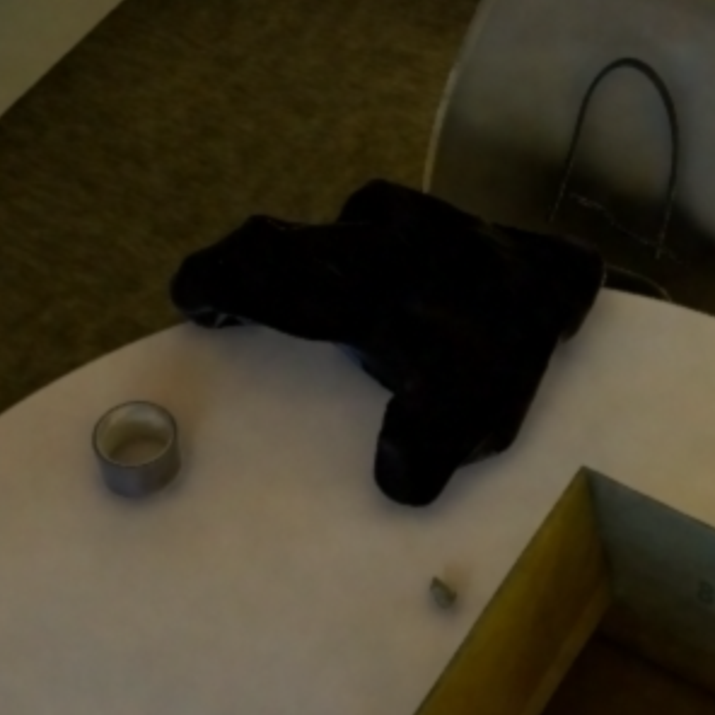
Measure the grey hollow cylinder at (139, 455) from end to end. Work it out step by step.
Physical span ≈ 10.2 cm
Endpoints: (126, 403), (150, 497)
Apparent span = √((150 - 126)² + (497 - 403)²) = 97 px
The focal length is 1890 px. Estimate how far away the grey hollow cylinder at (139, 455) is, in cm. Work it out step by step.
Distance from the camera = focal length × physical span / apparent span = 1890 × 10.2 / 97 = 198.7 cm
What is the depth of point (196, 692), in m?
1.825
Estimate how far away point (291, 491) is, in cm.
197.7
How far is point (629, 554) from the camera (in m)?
1.701
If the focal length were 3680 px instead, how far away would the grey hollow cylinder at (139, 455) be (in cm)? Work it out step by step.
Distance from the camera = focal length × physical span / apparent span = 3680 × 10.2 / 97 = 387.0 cm
